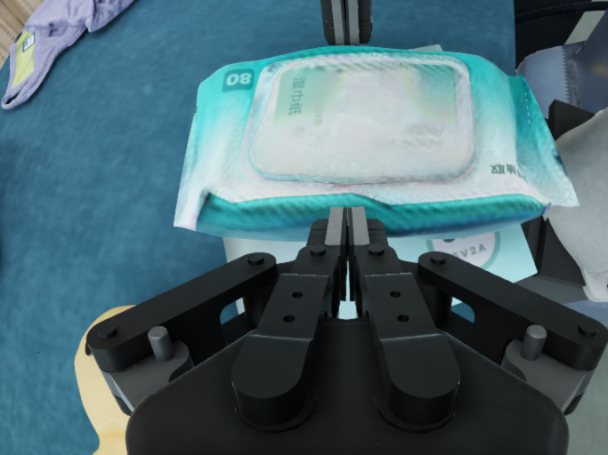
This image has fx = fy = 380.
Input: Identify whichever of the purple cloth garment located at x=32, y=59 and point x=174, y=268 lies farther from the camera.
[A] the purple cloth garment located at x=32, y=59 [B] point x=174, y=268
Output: A
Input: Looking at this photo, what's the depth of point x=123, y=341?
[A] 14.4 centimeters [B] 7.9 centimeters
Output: B
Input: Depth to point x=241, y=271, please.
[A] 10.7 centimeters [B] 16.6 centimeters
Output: A
